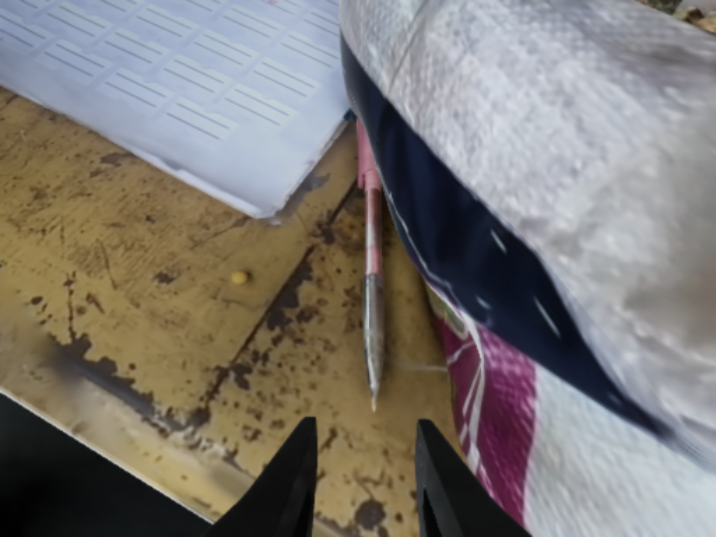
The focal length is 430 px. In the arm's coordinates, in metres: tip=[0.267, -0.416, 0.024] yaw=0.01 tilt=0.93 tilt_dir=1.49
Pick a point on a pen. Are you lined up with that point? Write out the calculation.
Pen: pixel (369, 295)
Going straight down, the gripper lands at: (349, 453)
Gap right in the picture ≈ 0.007 m
Gap up in the picture ≈ 0.054 m
Picture right, in the arm's axes = (cos(yaw), sin(yaw)) = (cos(0.01), sin(0.01)) = (1.000, 0.010)
Picture up, in the arm's axes = (-sin(yaw), cos(yaw)) = (-0.010, 1.000)
Move = gap right × picture right + gap up × picture up = 0.007 × (1.000, 0.010) + 0.054 × (-0.010, 1.000) = (0.006, 0.054) m
New position = tip + move = (0.267, -0.416) + (0.006, 0.054) = (0.273, -0.362) m
Length of the move = √(0.006² + 0.054²) = 0.054 m
Lined up (within 0.02 m)? 0.054 ≥ 0.02, so no
